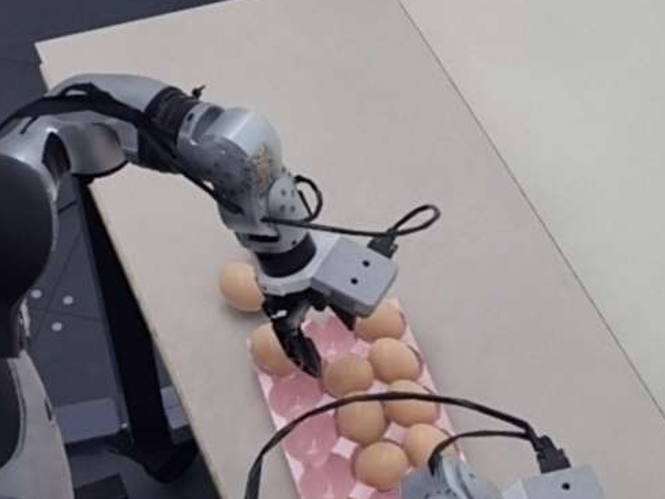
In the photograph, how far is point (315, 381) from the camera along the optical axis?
4.773 feet

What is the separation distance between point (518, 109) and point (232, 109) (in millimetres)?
489

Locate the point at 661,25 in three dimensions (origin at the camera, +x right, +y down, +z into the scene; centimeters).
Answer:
(34.6, -23.5, 176.1)

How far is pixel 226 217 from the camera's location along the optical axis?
1299mm

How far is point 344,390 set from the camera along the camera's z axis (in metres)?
1.431

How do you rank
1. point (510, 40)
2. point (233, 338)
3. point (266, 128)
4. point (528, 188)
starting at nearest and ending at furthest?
1. point (266, 128)
2. point (233, 338)
3. point (528, 188)
4. point (510, 40)

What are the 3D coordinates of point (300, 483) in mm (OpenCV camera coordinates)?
(-27, 197, 1394)

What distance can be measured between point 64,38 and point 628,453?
0.747 metres

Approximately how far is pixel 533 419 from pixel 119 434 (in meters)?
0.929

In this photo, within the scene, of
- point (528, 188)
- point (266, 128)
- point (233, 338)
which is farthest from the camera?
point (528, 188)

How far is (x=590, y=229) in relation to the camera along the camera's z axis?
1589 mm

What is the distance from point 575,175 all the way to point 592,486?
1.637 feet

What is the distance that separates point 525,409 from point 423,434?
0.121 m

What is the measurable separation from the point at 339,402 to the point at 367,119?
0.478m

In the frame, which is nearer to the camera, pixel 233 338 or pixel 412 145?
pixel 233 338

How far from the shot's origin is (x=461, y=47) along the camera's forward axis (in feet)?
5.729

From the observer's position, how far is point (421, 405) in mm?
1410

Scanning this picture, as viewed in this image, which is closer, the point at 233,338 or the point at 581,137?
the point at 233,338

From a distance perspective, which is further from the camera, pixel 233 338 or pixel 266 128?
pixel 233 338

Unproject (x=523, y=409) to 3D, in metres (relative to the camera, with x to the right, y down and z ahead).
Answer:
(0.169, 0.141, 1.460)

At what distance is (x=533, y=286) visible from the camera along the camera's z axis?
5.070 feet

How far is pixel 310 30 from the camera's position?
1764mm

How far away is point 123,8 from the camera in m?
2.963
